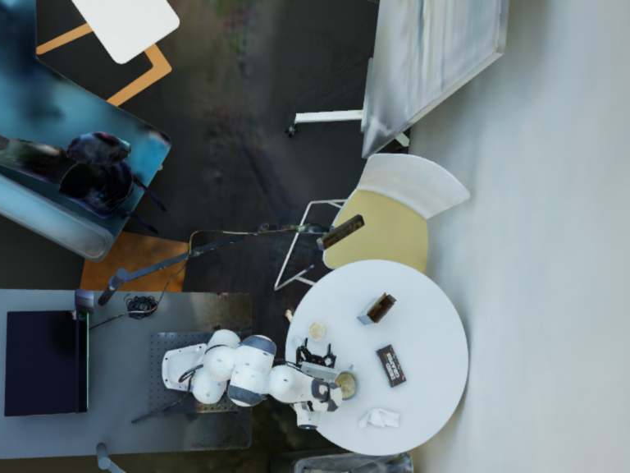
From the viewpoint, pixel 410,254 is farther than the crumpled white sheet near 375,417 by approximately 50 cm.
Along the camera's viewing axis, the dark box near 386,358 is 315 cm out.
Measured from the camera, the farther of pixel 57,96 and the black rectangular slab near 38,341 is pixel 57,96.
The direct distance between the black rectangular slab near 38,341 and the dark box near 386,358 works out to 128 cm.
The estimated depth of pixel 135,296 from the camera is 310 cm.
